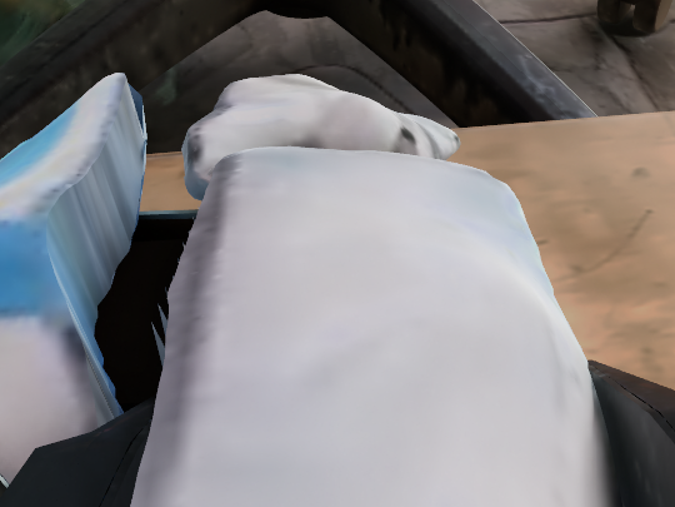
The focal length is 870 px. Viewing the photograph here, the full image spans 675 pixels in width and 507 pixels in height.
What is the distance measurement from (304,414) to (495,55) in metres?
0.362

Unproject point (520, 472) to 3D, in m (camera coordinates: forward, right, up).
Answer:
(0.093, 0.020, -0.023)

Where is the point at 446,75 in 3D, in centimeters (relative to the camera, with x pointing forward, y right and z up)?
(43.7, 5.5, 8.9)

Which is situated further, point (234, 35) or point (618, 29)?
point (618, 29)

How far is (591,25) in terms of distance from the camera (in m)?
0.701

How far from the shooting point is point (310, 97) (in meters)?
0.183

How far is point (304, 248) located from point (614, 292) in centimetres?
19.2

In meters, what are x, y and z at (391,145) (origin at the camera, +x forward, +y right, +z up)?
(0.179, 0.011, 0.022)

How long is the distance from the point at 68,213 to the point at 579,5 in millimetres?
651

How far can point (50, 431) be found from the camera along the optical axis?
12.9 centimetres

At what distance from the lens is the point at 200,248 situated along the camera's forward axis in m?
0.124

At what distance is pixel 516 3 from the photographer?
0.726m

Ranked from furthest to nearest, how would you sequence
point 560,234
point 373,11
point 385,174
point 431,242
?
point 373,11, point 560,234, point 385,174, point 431,242

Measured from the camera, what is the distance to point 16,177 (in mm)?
164

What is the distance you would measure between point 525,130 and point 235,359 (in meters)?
0.277

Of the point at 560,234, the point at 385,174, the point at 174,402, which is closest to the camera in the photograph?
the point at 174,402

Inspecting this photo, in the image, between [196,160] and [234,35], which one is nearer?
[196,160]

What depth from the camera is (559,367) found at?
111 millimetres

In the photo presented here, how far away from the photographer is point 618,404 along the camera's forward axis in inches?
4.44

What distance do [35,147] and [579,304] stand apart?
7.09 inches

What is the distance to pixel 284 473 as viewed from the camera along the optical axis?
8.4cm

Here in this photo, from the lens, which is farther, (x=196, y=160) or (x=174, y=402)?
(x=196, y=160)

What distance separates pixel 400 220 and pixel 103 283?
7.2 centimetres
